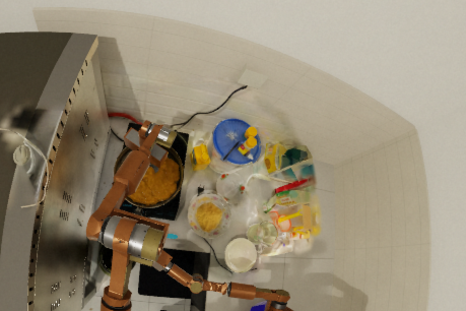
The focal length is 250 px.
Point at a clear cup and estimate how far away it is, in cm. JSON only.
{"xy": [262, 231], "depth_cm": 119.8}
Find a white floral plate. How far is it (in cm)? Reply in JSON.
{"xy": [198, 199], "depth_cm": 111.2}
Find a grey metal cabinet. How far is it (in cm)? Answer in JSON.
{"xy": [19, 272], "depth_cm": 36.0}
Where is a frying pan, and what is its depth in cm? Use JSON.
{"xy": [175, 159], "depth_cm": 97.5}
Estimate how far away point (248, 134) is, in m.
1.020
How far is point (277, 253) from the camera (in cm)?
115.4
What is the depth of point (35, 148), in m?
0.415
